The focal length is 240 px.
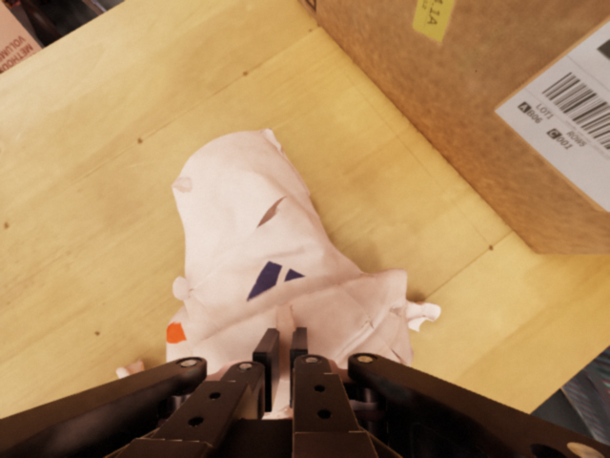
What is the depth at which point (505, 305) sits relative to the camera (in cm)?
24.2

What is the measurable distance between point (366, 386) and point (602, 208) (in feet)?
0.706

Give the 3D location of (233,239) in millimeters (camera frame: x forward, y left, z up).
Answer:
(152, 45, -6)

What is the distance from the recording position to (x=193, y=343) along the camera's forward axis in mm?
160

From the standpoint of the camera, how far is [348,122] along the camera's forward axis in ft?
0.853

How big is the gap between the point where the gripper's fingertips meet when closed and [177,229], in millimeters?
178

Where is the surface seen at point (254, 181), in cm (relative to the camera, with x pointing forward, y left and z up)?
(14.6, 3.1, 2.8)

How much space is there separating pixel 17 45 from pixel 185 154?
794mm

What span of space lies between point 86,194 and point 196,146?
0.398 ft

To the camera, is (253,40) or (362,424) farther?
(253,40)

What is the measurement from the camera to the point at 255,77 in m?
0.264

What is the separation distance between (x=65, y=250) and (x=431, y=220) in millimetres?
371

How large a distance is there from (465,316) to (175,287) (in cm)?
26.1

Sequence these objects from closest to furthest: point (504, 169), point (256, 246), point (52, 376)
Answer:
point (256, 246)
point (504, 169)
point (52, 376)

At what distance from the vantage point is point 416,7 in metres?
0.166

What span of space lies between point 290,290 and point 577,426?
5.653ft

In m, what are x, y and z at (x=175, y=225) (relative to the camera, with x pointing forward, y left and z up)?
(0.244, 0.131, 0.003)

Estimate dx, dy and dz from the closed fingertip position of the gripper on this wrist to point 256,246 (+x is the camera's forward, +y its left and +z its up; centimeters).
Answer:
(1.9, 2.0, 5.2)

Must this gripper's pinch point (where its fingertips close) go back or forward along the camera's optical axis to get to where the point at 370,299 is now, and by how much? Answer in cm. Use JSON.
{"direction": "forward", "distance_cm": 2.0}

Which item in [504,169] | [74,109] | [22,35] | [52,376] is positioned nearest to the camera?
[504,169]

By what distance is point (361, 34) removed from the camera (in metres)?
0.225

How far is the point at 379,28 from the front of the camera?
0.664ft

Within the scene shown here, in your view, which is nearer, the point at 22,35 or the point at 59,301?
the point at 59,301

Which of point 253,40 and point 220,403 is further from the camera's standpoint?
point 253,40

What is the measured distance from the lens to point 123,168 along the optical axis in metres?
0.250

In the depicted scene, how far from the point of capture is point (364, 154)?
25.6cm

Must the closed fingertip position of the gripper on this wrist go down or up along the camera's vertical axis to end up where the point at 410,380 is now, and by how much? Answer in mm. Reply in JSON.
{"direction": "up", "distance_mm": 22}
